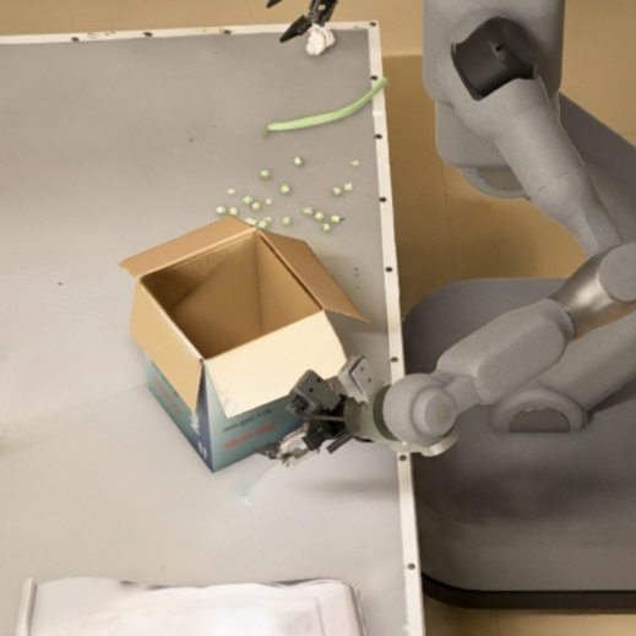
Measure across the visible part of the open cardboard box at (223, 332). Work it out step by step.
Actual span ≈ 32.6 cm
Endpoints: (149, 389), (319, 260)
Apparent span = √((319 - 149)² + (389 - 260)²) = 213 px
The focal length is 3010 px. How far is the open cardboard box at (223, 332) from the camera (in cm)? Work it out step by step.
Depth = focal length × actual span / apparent span = 3010 × 32.6 / 213 = 460.7 cm
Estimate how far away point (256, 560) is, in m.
4.33
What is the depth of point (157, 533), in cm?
436.9
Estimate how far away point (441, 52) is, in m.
4.21
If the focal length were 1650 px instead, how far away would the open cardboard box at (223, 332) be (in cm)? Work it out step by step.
Depth = focal length × actual span / apparent span = 1650 × 32.6 / 213 = 252.5 cm
